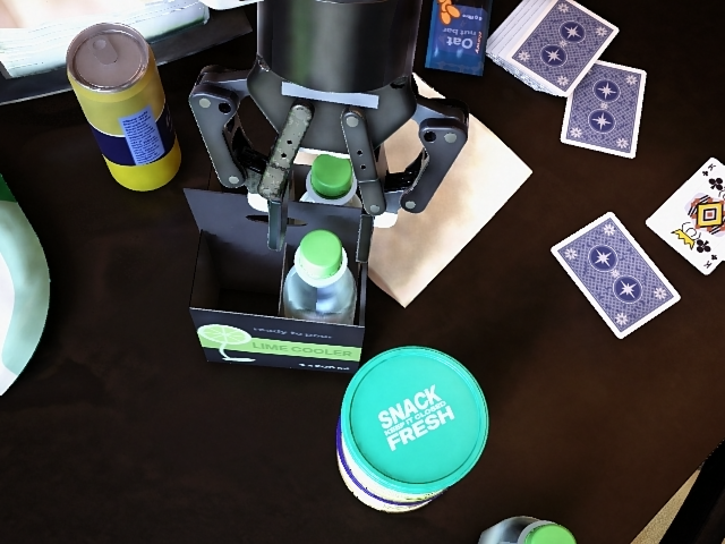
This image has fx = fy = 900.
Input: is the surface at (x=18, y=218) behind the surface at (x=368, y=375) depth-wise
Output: yes
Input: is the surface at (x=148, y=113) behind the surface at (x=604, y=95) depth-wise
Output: no
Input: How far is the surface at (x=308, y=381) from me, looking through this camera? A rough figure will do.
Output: approx. 67 cm
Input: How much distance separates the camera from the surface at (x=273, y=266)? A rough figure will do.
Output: approx. 63 cm
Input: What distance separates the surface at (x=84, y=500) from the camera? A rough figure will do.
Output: approx. 63 cm
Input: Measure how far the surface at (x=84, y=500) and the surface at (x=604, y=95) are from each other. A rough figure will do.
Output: approx. 52 cm
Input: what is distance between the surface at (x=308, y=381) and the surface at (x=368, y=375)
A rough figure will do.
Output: approx. 13 cm
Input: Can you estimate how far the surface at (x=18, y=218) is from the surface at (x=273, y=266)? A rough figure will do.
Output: approx. 20 cm
